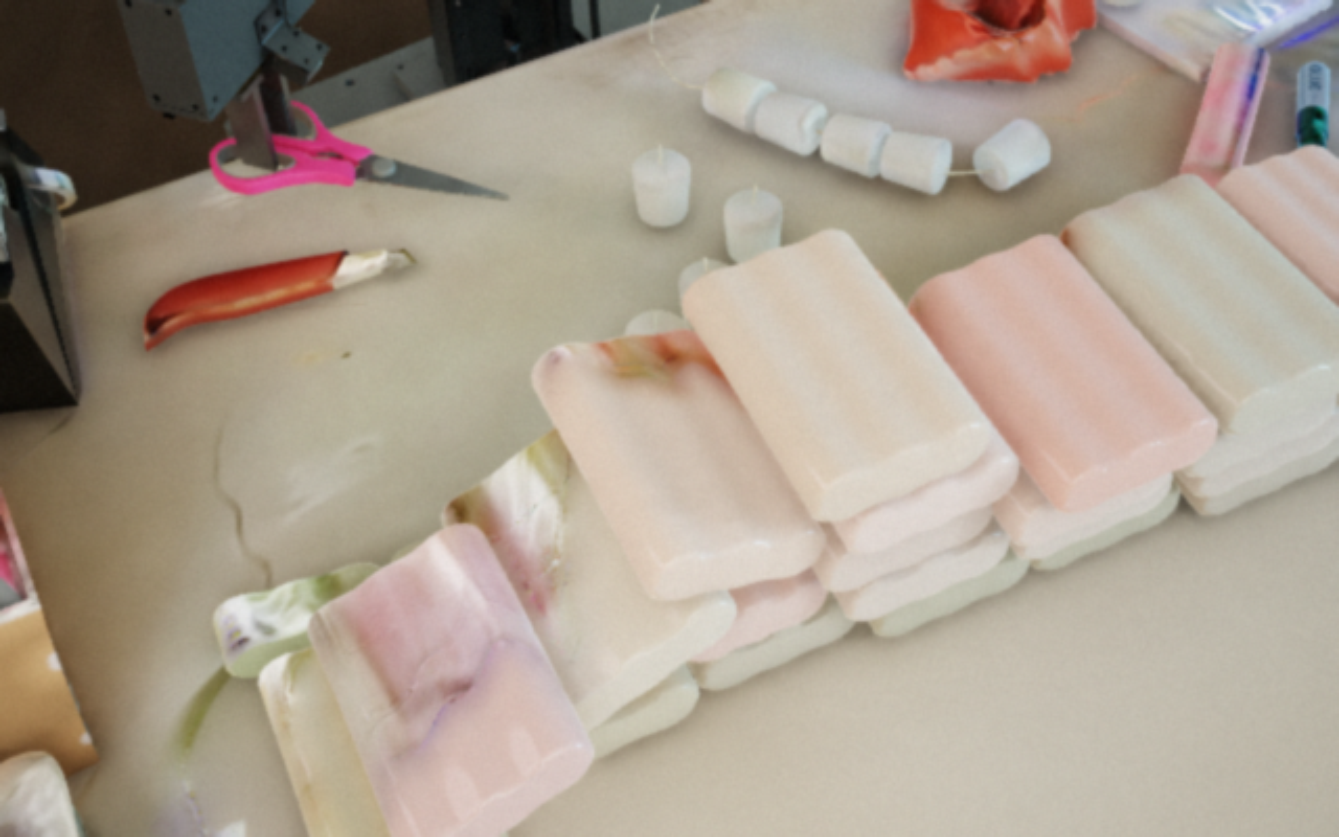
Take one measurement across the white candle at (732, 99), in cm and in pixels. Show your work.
Real size ≈ 3.6 cm
Opposite edges: (723, 120), (746, 73)
Apparent size = √((746 - 723)² + (120 - 73)²) = 52 px
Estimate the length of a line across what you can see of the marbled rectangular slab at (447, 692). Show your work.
Real size ≈ 10.4 cm
Opposite edges: (353, 740), (541, 646)
Apparent size = √((541 - 353)² + (740 - 646)²) = 210 px
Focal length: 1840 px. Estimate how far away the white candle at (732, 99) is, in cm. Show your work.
Distance = focal length · real size / apparent size = 1840 · 3.6 / 52 = 127.4 cm
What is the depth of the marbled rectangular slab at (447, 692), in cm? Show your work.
Distance = focal length · real size / apparent size = 1840 · 10.4 / 210 = 91.1 cm
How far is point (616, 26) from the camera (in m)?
2.074
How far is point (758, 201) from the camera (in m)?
1.191
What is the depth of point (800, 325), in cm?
94.3
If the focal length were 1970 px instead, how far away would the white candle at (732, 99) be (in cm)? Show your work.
Distance = focal length · real size / apparent size = 1970 · 3.6 / 52 = 136.4 cm
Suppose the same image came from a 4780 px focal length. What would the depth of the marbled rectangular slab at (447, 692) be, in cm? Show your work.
Distance = focal length · real size / apparent size = 4780 · 10.4 / 210 = 236.7 cm
